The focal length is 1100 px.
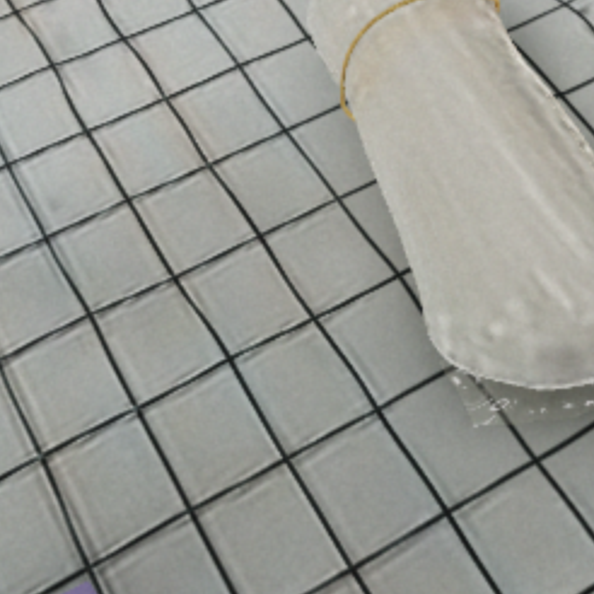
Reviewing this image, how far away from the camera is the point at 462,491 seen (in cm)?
38.4

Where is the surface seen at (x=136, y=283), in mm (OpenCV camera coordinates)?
(-64, -6, 445)

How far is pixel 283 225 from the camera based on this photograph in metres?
0.455

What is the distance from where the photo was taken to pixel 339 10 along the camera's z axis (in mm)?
450

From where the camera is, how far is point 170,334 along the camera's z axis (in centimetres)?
43.0

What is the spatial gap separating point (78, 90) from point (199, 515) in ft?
0.715

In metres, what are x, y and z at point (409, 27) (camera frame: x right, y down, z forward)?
(0.045, -0.107, 0.433)

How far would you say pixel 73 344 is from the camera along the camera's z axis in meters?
0.431

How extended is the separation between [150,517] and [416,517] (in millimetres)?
92

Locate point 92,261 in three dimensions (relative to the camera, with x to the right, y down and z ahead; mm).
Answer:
(-82, -14, 452)

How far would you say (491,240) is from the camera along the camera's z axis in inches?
15.09

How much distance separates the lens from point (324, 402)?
0.408 m

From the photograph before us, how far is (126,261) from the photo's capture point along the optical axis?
451 millimetres

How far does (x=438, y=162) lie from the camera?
0.403m
